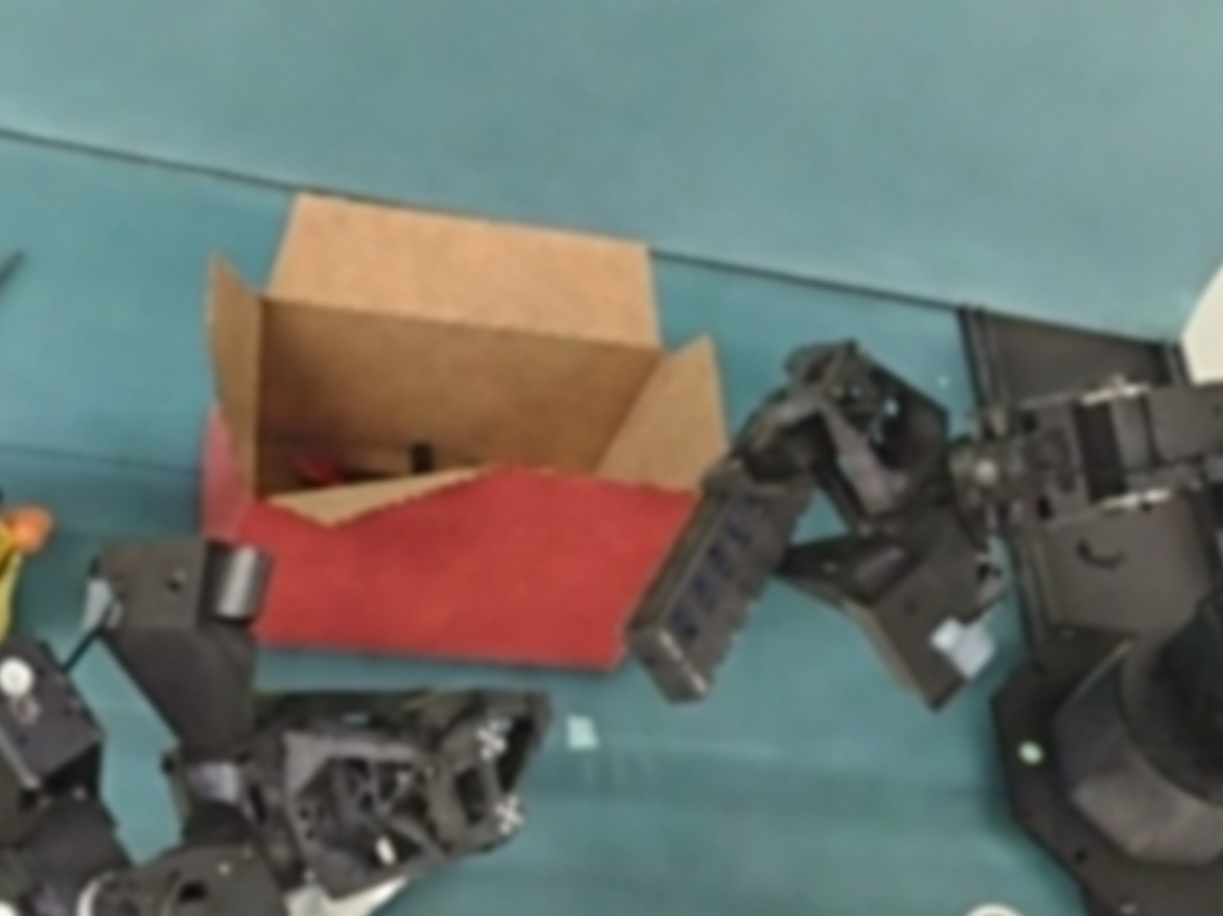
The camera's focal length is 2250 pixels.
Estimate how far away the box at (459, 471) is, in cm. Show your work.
Actual span: about 24.7 cm
Endpoints: (446, 654), (479, 220)
Span in pixels = sqrt((479 - 446)^2 + (654 - 220)^2) = 435 px
Depth = focal length * actual span / span in pixels = 2250 * 24.7 / 435 = 127.8 cm
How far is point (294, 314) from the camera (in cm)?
124.6
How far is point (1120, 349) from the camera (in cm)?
169.7
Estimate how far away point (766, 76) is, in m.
1.456
